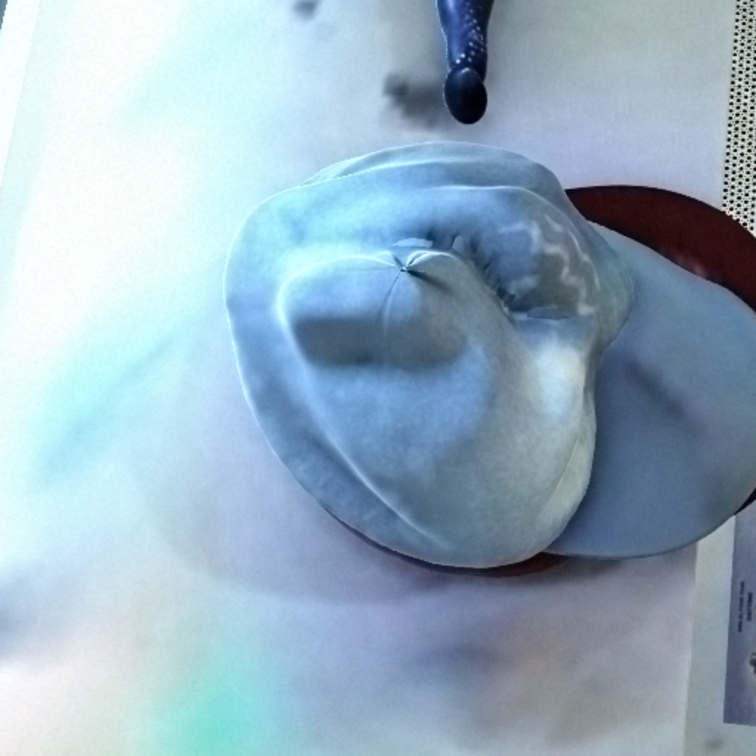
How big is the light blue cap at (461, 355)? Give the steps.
True size ≈ 25.1 cm
Endpoints: (249, 212), (717, 528)
Size in pixels = sqrt((717 - 249)^2 + (528 - 212)^2) = 565 px
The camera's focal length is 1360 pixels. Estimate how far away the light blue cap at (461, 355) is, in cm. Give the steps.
Depth = focal length * true size / size in pixels = 1360 * 25.1 / 565 = 60.4 cm
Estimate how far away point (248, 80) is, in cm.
75.4
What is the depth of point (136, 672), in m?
0.68
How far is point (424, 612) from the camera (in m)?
0.66
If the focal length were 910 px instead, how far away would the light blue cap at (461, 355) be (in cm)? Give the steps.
Depth = focal length * true size / size in pixels = 910 * 25.1 / 565 = 40.4 cm
